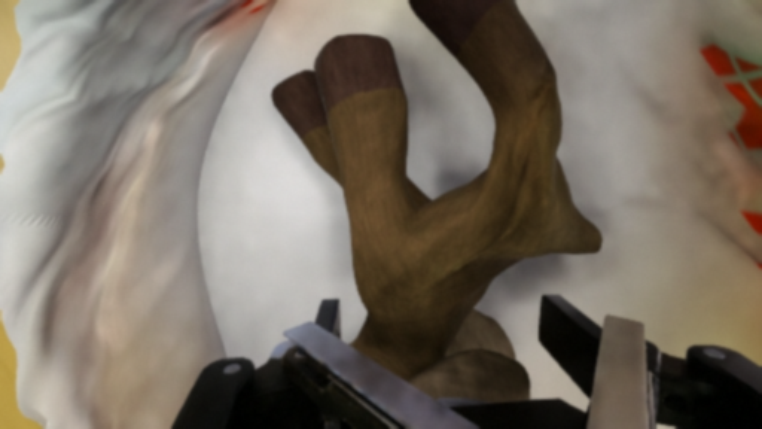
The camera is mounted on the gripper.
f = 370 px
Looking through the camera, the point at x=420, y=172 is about eighteen centimetres away.
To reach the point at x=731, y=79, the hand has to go right.
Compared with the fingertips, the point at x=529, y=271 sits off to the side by five centimetres to the right.
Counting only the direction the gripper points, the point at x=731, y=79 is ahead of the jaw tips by two centimetres.
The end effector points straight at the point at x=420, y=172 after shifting zero centimetres to the left and six centimetres up.
